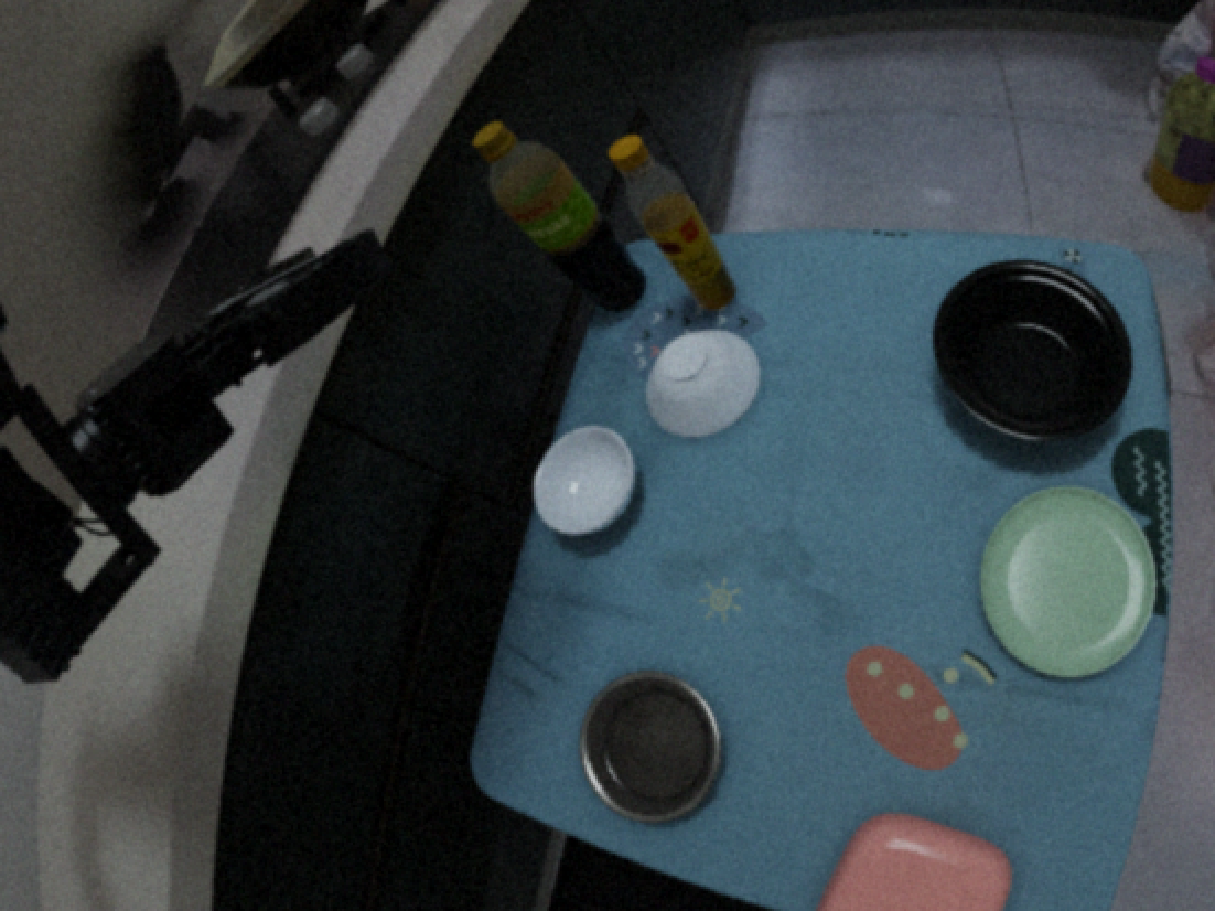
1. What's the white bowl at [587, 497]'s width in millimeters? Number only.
98
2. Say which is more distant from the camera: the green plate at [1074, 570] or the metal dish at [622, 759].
metal dish
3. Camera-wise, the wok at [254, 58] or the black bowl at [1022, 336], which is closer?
black bowl
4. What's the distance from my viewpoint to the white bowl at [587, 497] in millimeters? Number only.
563
